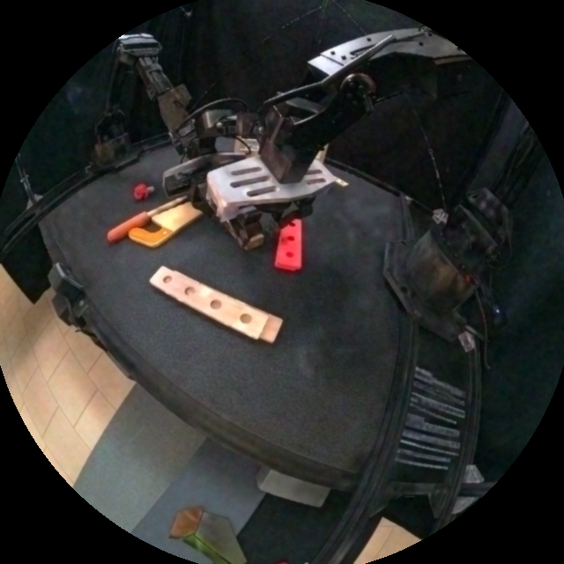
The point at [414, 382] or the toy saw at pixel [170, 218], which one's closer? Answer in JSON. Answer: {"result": "point at [414, 382]"}
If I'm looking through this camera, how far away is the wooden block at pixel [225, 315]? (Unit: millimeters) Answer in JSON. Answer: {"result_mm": 203}
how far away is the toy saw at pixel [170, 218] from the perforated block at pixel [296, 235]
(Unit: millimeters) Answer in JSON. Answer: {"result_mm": 210}
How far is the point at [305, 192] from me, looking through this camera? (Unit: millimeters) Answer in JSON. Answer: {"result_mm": 186}
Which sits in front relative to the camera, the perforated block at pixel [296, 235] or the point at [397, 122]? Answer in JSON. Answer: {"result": "perforated block at pixel [296, 235]"}
